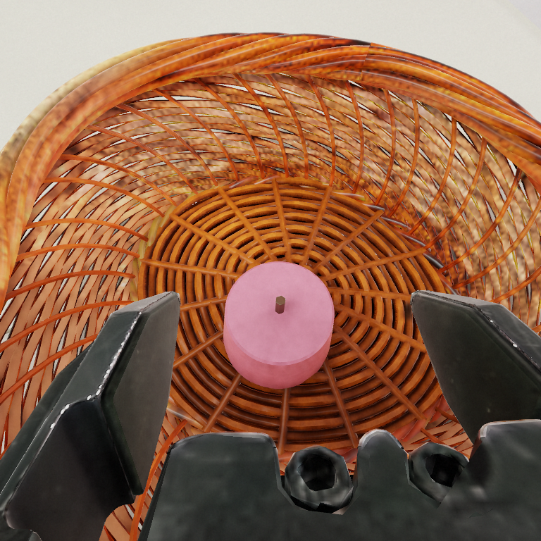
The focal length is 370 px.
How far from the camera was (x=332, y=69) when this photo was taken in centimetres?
18.8

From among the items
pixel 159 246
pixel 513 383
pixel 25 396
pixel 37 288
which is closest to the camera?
pixel 513 383

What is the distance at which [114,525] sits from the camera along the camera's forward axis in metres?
0.12

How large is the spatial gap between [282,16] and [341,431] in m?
0.36

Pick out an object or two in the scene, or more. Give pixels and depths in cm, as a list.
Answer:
- pink candle (261, 320): 15.9 cm

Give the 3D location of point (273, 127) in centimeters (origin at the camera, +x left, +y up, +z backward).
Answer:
(-0.2, 8.6, -22.1)

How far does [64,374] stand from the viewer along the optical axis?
0.07 m

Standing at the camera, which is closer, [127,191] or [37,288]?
[37,288]

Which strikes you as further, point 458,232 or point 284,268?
point 458,232

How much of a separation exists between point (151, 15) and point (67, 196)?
0.834 ft

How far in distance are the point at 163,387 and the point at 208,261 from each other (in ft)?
0.41

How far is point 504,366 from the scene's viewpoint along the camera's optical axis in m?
0.07

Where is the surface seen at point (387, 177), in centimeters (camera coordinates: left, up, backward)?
(-7.1, 5.7, -22.3)

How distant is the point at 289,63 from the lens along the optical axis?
0.618 feet

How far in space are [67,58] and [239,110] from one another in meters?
0.20

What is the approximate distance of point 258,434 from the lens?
0.03 metres

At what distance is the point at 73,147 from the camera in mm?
186

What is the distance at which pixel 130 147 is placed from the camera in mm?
206
